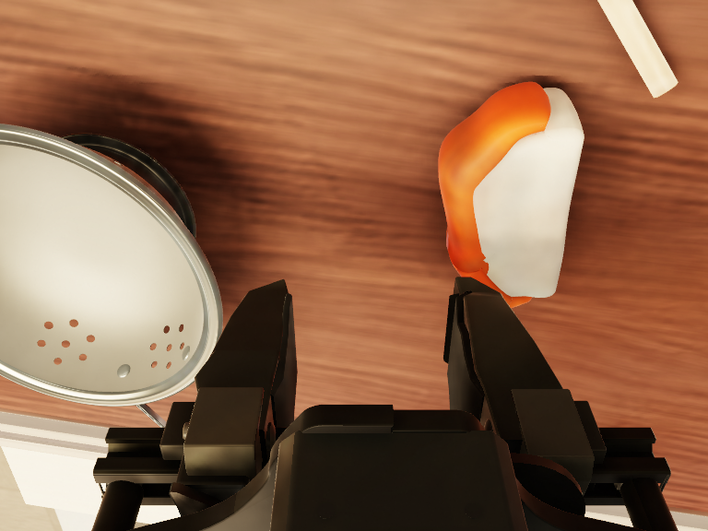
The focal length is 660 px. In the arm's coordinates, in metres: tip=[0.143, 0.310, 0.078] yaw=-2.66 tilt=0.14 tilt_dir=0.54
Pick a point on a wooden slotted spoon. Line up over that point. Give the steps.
Wooden slotted spoon: at (657, 70)
Spot straight below the gripper: (391, 201)
Gap right in the image ≈ 0.063 m
Gap up in the image ≈ 0.045 m
Image right, in the arm's axes = (cos(yaw), sin(yaw)) = (cos(-2.66), sin(-2.66)) = (-0.886, -0.463)
Image up, in the arm's axes = (-sin(yaw), cos(yaw)) = (0.463, -0.886)
Move = gap right · image right + gap up · image up = 0.063 · (-0.886, -0.463) + 0.045 · (0.463, -0.886) = (-0.035, -0.069) m
Target = tip + move = (0.143, 0.310) + (-0.035, -0.069) = (0.108, 0.241) m
Distance to move = √((-0.035)² + (-0.069)²) = 0.077 m
Lined up already (within 0.02 m)? 0.077 ≥ 0.02, so no
